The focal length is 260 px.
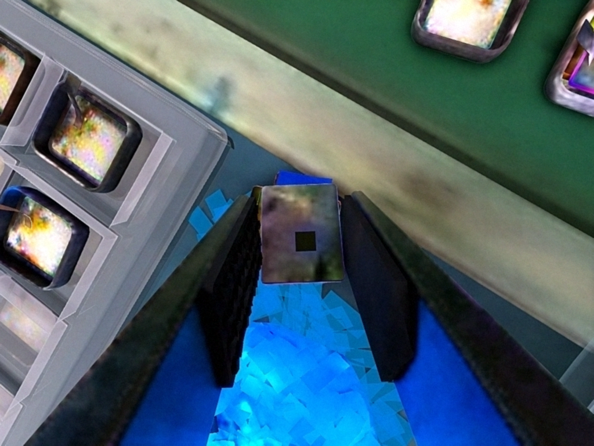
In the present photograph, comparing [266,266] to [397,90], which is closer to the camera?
[266,266]

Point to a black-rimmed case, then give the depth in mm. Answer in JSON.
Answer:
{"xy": [80, 147], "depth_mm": 127}

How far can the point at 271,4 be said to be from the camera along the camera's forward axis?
129mm

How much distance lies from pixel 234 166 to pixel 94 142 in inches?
2.64

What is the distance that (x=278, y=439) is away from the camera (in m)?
0.125

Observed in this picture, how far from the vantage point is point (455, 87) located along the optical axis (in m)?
0.117

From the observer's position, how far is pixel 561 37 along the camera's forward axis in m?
0.110

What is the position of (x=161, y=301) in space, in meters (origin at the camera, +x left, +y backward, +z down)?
(0.020, -0.038, 0.011)

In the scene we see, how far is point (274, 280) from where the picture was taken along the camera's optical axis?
3.54 inches

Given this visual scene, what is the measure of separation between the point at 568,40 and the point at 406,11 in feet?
0.216

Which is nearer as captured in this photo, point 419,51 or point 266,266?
point 266,266

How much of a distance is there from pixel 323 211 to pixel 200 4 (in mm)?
129

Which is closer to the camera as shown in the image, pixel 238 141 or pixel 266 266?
pixel 266 266

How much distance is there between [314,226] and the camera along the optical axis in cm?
9.6

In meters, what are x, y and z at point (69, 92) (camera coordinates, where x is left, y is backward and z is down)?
(0.099, -0.114, -0.057)

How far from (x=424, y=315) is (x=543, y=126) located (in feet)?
0.415

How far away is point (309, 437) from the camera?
4.86 inches

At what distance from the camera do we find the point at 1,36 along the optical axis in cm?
12.6
